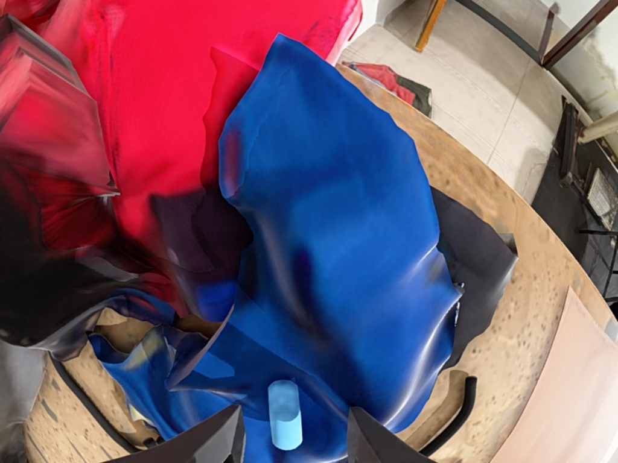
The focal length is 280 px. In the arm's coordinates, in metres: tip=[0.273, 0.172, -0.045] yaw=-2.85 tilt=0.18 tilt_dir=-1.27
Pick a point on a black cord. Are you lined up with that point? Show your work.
Black cord: pixel (63, 370)
Spot straight below the gripper: (296, 412)
Gap right in the picture ~ -0.149 m
Gap up in the picture ~ -0.028 m (measured parallel to the ground, though from here the point appears above the landing spot)
Picture right, in the arm's axes = (cos(yaw), sin(yaw)) = (cos(-2.85), sin(-2.85)) = (-0.958, -0.287)
Picture up, in the arm's axes = (-sin(yaw), cos(yaw)) = (0.287, -0.958)
Move = gap right * picture right + gap up * picture up = -0.149 * (-0.958, -0.287) + (-0.028) * (0.287, -0.958) = (0.135, 0.070) m
Goal = tip + move = (0.273, 0.172) + (0.135, 0.070) = (0.408, 0.242) m
Distance to move = sqrt(0.135**2 + 0.070**2) = 0.152 m
Lined up (within 0.02 m)? 0.152 >= 0.02, so no
